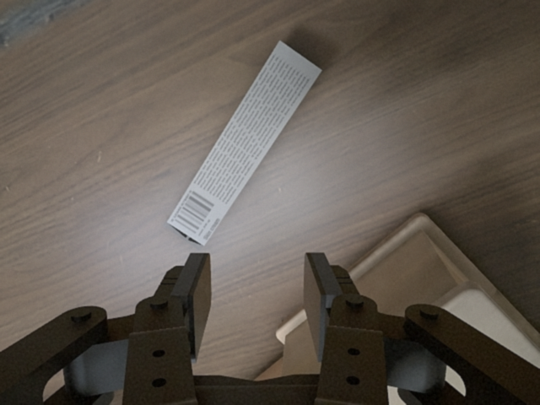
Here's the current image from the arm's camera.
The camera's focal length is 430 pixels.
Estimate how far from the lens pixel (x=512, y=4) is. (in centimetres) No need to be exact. It's about 26 centimetres away.
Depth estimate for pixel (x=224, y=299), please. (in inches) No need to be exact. I'd estimate 14 inches.
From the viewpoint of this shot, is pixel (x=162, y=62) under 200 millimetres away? No.
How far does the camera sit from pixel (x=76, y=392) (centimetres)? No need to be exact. It's roughly 11 centimetres from the lens.
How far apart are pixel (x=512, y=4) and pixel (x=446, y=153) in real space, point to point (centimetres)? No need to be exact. Roughly 10 centimetres.
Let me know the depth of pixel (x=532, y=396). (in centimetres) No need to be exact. It's about 8 centimetres away.
